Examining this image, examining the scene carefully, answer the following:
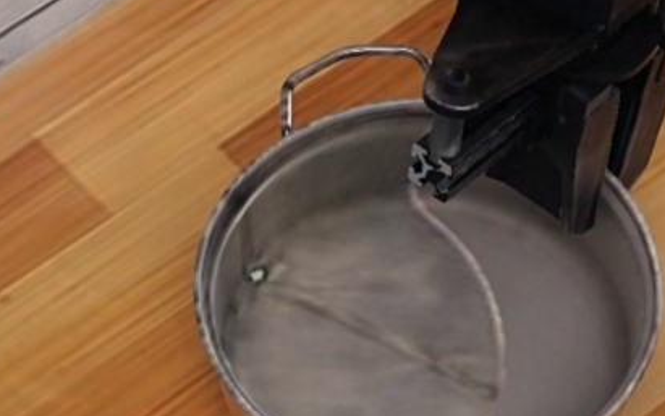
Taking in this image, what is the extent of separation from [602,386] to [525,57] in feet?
0.29

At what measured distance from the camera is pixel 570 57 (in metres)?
0.83

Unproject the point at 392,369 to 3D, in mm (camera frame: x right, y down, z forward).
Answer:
(13, 34, 883)

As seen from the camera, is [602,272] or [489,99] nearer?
[489,99]

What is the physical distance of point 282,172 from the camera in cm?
88.5

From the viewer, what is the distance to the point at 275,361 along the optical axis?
88.4 centimetres

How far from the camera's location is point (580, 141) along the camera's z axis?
2.779 ft

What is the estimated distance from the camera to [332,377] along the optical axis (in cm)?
88.2

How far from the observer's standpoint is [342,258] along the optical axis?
90.0cm

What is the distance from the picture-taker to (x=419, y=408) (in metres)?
0.88

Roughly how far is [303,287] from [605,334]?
0.07m

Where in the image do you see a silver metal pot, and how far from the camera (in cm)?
(350, 386), 88.1 cm

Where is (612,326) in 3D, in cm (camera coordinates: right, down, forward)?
(6.0, 2.5, 88.9)

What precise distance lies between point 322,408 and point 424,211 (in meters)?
0.06

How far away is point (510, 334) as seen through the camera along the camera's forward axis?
2.916ft

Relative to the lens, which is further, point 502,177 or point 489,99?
point 502,177
